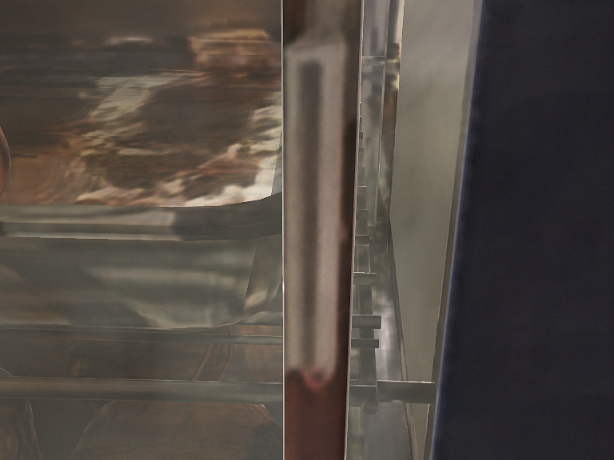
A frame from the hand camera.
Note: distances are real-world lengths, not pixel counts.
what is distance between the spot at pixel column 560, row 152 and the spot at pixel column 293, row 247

3.8 centimetres.

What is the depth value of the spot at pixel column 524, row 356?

11.7 centimetres.

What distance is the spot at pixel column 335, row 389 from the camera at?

12.3 centimetres.

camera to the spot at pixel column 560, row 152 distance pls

10.2 centimetres.

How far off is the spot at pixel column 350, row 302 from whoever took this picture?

11.7 centimetres.

